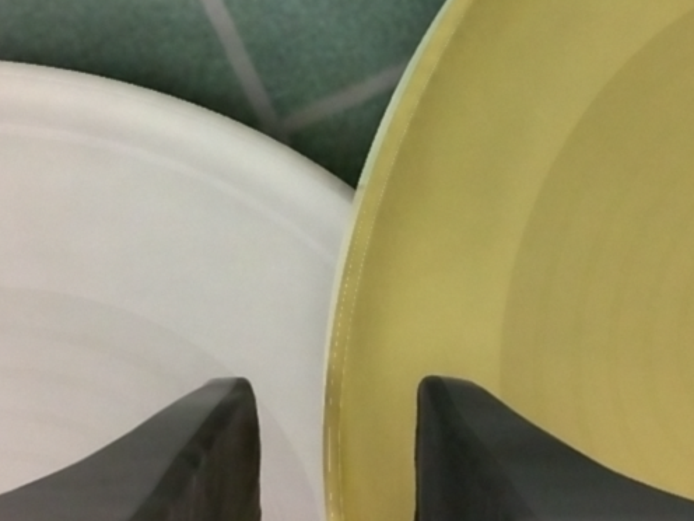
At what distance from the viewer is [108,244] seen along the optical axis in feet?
0.49

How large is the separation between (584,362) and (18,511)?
0.344 feet

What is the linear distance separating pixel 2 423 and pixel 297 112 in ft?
0.22

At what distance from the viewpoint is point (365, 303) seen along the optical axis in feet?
0.44

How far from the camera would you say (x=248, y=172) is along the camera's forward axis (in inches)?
5.75

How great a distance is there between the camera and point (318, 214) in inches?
5.91

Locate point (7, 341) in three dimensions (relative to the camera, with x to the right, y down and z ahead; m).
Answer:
(-0.051, 0.012, 0.149)

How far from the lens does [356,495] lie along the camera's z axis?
14.0 cm

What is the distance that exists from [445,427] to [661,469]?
0.09 m

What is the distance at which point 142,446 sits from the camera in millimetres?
84

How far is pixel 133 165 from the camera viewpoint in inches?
5.72

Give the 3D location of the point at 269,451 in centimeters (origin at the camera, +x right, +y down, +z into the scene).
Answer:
(-1.3, 3.2, 16.6)

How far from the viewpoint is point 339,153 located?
0.16 meters

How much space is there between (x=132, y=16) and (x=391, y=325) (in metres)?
0.06

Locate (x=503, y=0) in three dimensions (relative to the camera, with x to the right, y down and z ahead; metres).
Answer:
(0.021, -0.036, 0.132)

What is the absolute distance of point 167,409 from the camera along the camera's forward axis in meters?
0.10
